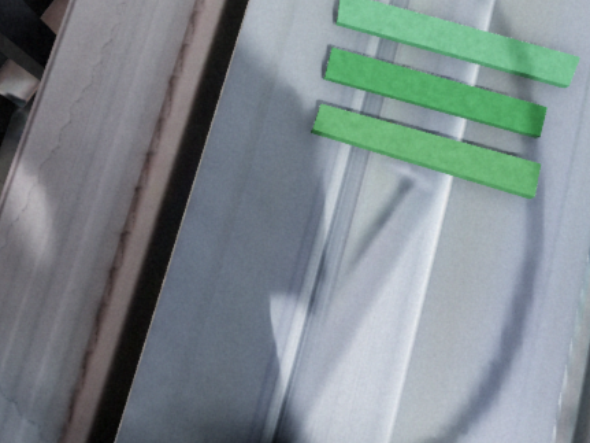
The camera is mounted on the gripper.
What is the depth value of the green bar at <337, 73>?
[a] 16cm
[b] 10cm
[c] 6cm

a

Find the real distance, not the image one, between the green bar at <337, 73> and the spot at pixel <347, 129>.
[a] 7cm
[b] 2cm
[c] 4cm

b

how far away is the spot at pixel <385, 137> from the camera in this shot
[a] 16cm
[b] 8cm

a

